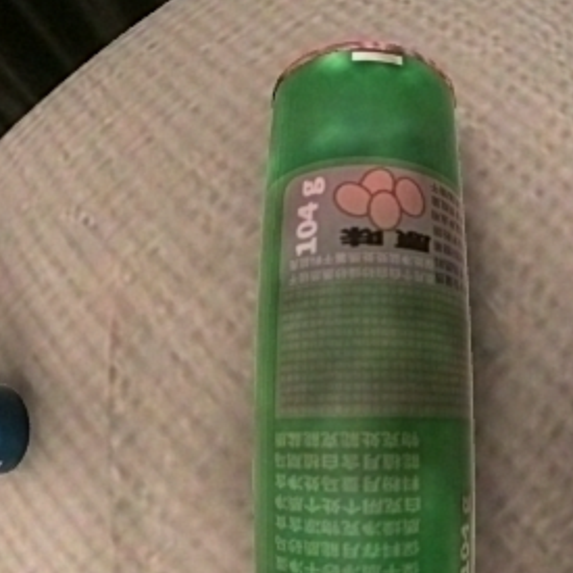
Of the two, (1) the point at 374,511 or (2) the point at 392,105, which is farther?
(2) the point at 392,105

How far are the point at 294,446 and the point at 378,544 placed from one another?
0.031 m

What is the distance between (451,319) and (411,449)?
0.036 m

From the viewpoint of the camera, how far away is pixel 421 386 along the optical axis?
0.118 m

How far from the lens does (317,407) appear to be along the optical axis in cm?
11.9

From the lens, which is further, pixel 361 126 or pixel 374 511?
pixel 361 126

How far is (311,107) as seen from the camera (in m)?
0.147

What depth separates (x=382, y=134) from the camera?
0.137 m

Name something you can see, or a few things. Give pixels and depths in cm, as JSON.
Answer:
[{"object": "green chip can", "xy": [338, 436], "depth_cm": 11.5}]

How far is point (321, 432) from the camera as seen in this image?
0.117 meters

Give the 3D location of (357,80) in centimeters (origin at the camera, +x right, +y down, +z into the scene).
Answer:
(1.9, -6.1, 14.3)

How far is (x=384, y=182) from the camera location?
132 mm

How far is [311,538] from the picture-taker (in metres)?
0.110

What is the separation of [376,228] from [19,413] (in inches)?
6.32

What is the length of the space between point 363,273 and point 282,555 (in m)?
0.072

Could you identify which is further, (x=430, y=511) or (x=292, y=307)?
(x=292, y=307)

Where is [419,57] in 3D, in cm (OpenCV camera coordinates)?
(3.9, -7.3, 14.9)

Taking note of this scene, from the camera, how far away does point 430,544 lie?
0.107m
